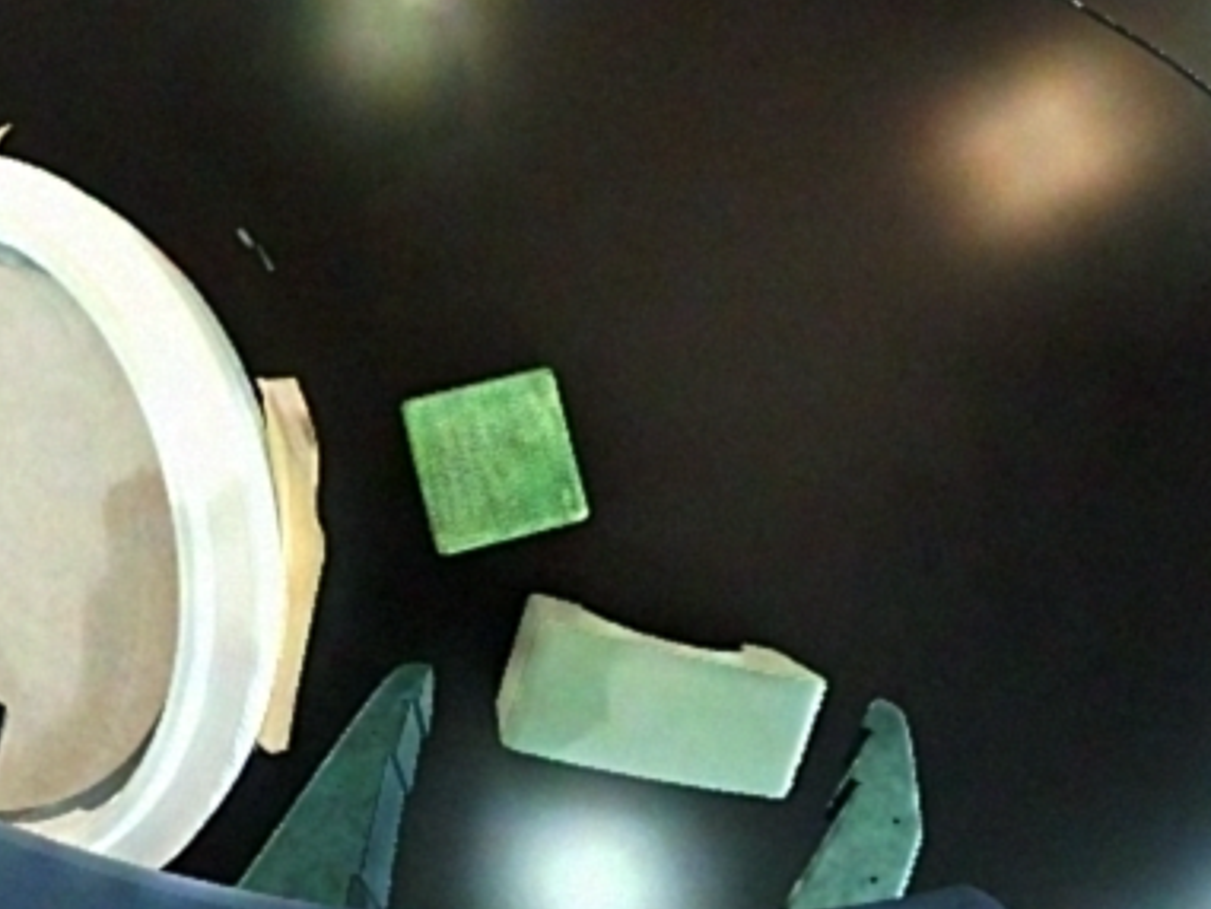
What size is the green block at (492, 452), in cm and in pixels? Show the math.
True span ≈ 2.9 cm
Opposite edges: (475, 384), (513, 536)
Span in the image = √((513 − 475)² + (536 − 384)²) = 157 px
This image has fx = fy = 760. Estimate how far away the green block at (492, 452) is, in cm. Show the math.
Distance = focal length × true span ÷ span in the image = 760 × 2.9 ÷ 157 = 14.0 cm
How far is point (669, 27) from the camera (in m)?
0.186
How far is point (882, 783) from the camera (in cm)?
8.8
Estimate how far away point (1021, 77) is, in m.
0.200
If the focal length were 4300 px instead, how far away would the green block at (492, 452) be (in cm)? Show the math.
Distance = focal length × true span ÷ span in the image = 4300 × 2.9 ÷ 157 = 79.4 cm
